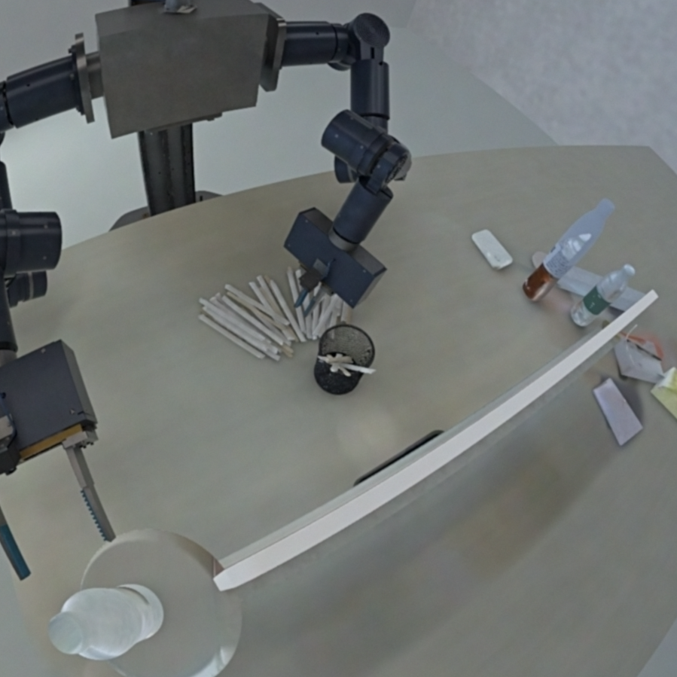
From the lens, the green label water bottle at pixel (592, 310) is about 34.5 inches away.
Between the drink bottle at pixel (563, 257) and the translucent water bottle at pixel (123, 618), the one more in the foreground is the translucent water bottle.
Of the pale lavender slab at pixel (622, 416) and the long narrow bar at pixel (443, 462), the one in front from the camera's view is the long narrow bar.
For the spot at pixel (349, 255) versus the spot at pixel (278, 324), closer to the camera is the spot at pixel (349, 255).
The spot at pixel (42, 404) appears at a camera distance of 11.3 inches.
